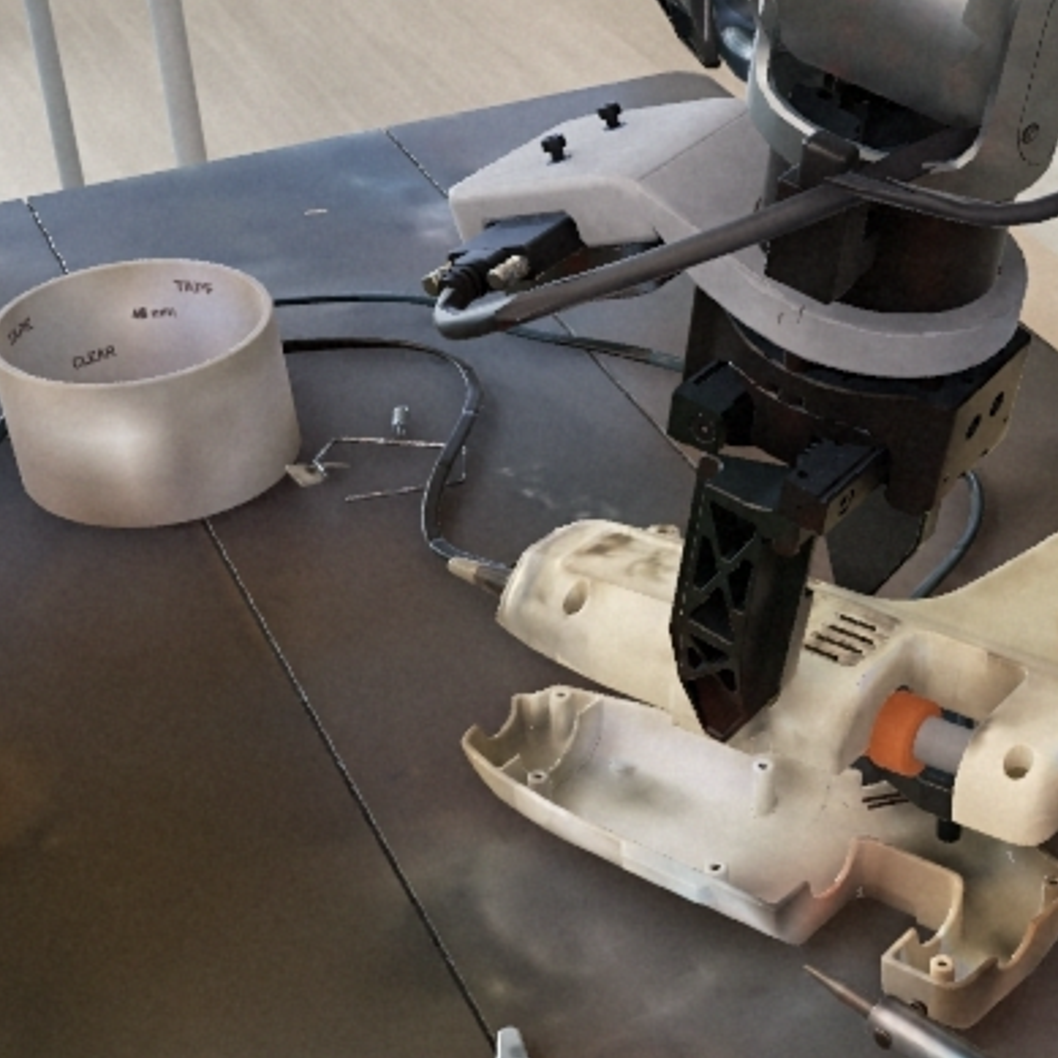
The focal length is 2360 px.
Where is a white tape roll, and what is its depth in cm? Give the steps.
Pixel: (121, 412)
Opposite edges: (6, 420), (285, 365)
Size in pixels = √((285 - 6)² + (420 - 365)²) = 284 px
Actual size ≈ 8.4 cm
Distance = focal length × actual size / size in pixels = 2360 × 8.4 / 284 = 69.8 cm
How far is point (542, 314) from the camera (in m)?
0.434
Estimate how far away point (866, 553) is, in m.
0.552
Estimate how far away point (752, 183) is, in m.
0.476
